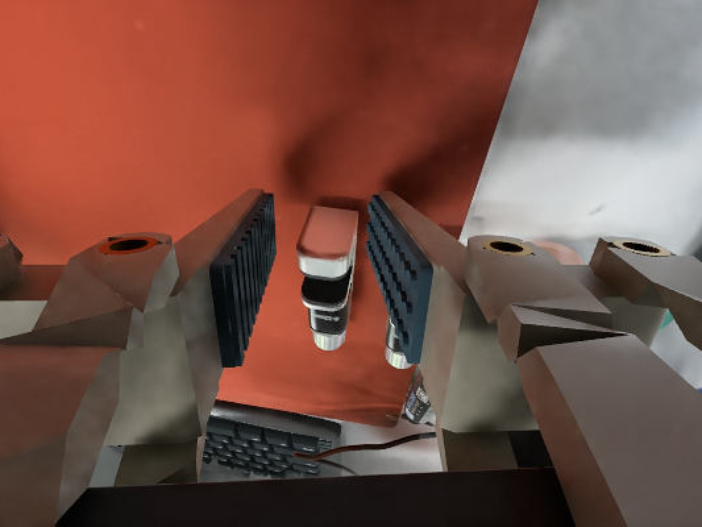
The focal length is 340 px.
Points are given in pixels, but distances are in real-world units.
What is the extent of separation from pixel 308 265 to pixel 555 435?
0.281ft

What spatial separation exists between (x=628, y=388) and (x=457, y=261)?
3.3cm

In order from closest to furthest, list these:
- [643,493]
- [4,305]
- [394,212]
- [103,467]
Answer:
[643,493]
[4,305]
[394,212]
[103,467]

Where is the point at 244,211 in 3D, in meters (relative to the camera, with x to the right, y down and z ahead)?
(-0.024, -0.012, 0.076)

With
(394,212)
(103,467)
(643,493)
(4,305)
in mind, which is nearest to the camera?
(643,493)

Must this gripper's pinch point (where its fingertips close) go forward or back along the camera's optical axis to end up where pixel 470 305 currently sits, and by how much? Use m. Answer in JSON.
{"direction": "back", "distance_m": 0.061}

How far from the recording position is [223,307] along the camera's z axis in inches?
2.06

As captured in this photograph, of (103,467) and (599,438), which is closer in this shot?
(599,438)

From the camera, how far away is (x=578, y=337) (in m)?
0.027

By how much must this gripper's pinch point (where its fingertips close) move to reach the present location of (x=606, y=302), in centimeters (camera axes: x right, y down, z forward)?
(4.0, 1.6, -6.0)

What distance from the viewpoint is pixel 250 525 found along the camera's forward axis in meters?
0.018

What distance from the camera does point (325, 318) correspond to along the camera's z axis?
134 millimetres

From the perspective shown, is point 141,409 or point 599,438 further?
point 141,409

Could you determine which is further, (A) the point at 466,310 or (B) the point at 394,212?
(B) the point at 394,212

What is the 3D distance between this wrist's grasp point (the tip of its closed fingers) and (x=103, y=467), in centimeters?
62.3

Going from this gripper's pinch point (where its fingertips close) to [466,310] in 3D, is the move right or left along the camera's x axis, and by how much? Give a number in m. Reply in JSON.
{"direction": "right", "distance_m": 0.023}

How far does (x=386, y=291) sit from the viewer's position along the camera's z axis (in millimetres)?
75

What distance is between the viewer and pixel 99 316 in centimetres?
2.6

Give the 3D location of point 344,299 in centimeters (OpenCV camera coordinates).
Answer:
(-0.3, 1.2, 11.7)

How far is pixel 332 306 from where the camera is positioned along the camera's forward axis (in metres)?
0.116

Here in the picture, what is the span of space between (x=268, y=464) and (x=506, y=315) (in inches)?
14.85

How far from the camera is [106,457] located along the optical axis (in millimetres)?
509

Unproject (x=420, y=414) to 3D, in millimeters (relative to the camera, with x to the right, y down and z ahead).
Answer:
(39, 86, 196)

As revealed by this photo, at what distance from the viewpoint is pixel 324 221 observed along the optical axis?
0.110 metres

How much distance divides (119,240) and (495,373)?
5.1cm
